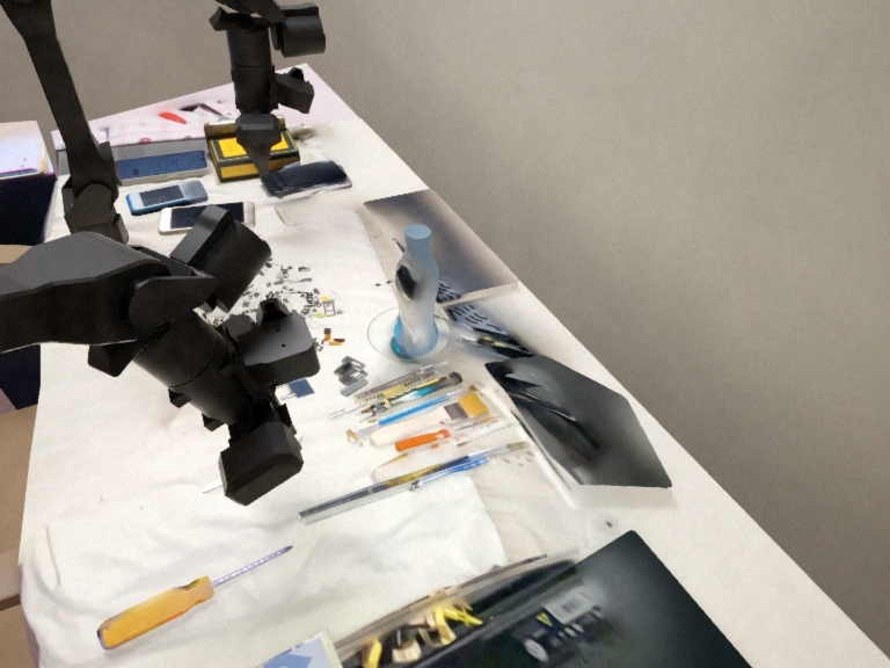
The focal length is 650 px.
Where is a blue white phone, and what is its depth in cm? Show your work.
Position in the image: (137, 208)
Edges: (128, 205), (204, 190)
Size in the image = sqrt((204 - 128)^2 + (205 - 190)^2) = 77 px
True size ≈ 12.3 cm
Depth = focal length * true size / size in the image = 650 * 12.3 / 77 = 103.8 cm
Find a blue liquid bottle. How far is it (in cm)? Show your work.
Position in the image: (423, 276)
Edges: (397, 299), (435, 300)
Size in the image = sqrt((435 - 397)^2 + (300 - 299)^2) = 38 px
True size ≈ 4.7 cm
Depth = focal length * true size / size in the image = 650 * 4.7 / 38 = 80.4 cm
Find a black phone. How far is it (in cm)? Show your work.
Position in the image: (326, 173)
Edges: (265, 187), (341, 169)
Size in the image = sqrt((341 - 265)^2 + (187 - 169)^2) = 78 px
True size ≈ 14.1 cm
Depth = focal length * true size / size in the image = 650 * 14.1 / 78 = 117.5 cm
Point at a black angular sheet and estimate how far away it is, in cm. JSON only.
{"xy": [582, 430], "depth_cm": 72.6}
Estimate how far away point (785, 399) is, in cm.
82.1
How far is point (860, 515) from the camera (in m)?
0.773
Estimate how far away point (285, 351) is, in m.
0.525
